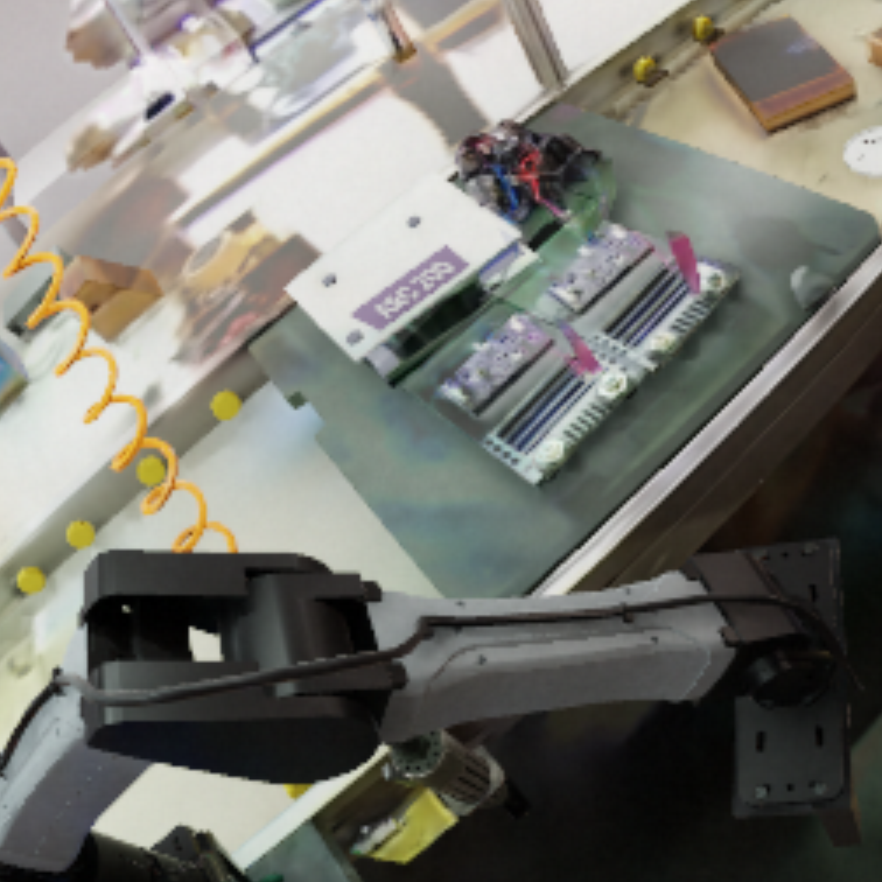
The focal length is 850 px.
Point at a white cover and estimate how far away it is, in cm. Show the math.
Location: (428, 281)
Endpoints: (336, 342), (482, 206)
Size in the image = √((482 − 336)² + (342 − 206)²) = 200 px
Real size ≈ 23.9 cm
Depth = focal length × real size ÷ size in the image = 850 × 23.9 ÷ 200 = 101.6 cm
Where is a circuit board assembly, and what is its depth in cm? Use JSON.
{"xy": [642, 316], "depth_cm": 84.0}
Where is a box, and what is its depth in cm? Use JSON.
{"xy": [792, 68], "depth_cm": 116.1}
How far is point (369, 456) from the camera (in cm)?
86.5
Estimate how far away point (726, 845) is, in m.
1.110
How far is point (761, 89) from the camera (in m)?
1.152
